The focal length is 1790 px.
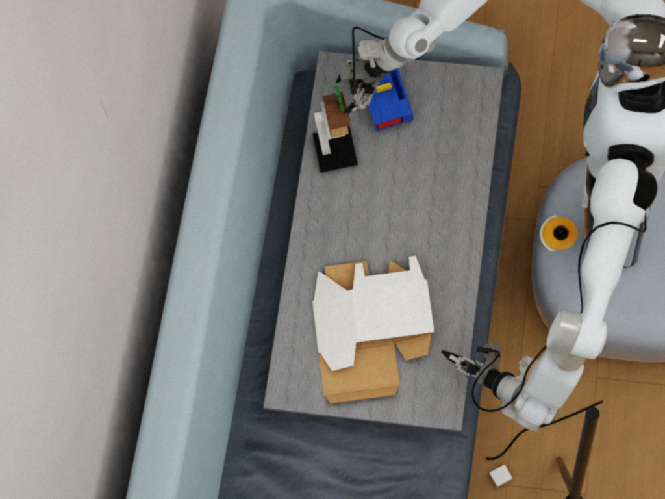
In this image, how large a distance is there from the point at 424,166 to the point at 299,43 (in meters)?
0.522

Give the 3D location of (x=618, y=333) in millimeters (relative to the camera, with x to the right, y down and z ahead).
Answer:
(771, 227, 4812)

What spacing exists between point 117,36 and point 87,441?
94.7 centimetres

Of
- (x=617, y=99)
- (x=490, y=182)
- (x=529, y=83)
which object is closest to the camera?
(x=617, y=99)

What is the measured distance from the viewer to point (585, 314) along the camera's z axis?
3.912 m

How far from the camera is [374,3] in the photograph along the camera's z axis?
4746 mm

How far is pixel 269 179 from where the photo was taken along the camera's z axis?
480.1 centimetres

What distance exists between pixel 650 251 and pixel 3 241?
210.1 cm

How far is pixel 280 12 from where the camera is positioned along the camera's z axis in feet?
15.479

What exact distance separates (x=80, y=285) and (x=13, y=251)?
52.3 cm

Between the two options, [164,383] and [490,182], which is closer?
[164,383]

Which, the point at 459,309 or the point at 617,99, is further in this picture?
the point at 459,309

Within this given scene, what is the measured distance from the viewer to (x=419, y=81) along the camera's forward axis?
476.5 centimetres

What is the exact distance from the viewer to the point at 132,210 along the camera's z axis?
434.7cm

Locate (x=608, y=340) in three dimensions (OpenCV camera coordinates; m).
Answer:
(0.747, 0.245, 4.831)

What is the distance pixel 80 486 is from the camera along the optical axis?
416.8cm

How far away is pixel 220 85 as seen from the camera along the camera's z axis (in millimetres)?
4561

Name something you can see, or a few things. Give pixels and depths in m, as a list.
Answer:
- tripod (580, 472): 4.017 m
- clock stand (332, 160): 4.691 m
- box (349, 364): 4.474 m
